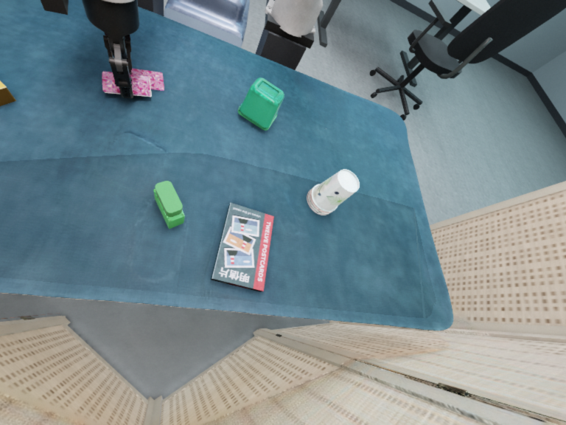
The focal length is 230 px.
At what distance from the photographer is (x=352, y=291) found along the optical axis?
1.656 ft

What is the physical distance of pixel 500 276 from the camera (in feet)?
2.635

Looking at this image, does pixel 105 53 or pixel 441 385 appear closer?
pixel 441 385

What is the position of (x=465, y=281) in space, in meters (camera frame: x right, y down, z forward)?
(0.610, 0.238, 0.877)

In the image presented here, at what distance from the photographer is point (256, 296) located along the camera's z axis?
16.06 inches

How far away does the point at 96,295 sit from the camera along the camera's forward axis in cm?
29.9

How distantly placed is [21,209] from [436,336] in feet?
3.386

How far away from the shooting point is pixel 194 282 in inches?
14.51

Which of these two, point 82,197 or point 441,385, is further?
point 441,385

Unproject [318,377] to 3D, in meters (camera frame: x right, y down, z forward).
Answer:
(0.074, 0.389, 0.552)

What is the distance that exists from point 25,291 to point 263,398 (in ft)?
1.790

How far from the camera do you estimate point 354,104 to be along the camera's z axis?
0.789 meters

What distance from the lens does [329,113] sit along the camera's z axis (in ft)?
2.341

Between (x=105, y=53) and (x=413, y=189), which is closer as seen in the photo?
(x=105, y=53)

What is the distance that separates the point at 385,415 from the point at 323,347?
0.300 metres

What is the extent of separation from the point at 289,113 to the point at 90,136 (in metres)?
0.470

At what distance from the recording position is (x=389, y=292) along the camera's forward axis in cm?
54.7
